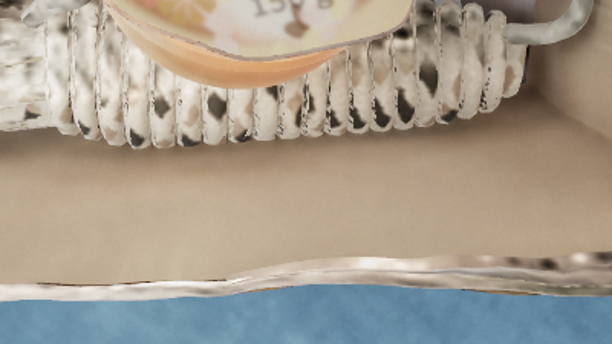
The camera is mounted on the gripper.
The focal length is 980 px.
I'd like the distance from the camera to the point at (86,84).
Relative to the camera, the point at (86,84) sits at a depth of 25.4 cm.
what is distance between the point at (150,89) and the point at (380,159)
Measured point to point, the point at (150,89) and the point at (380,159) are 6.2 cm apart.
14 cm: is the point at (445,127) farther than that from the camera? Answer yes or no.
yes
Is the point at (380,159) more distant from the camera than 30 cm? Answer yes or no.
no
Along the viewing direction, how far away is the point at (150,89)?
The range from the camera to the point at (150,89) is 25.6 cm.
Give me the range from the camera to the point at (441,303).
Looking through the camera, the point at (441,303) is about 35.4 cm away.
What is the distance between the camera and the point at (488,332)?
From the look of it, the point at (488,332) is 35.7 cm from the camera.
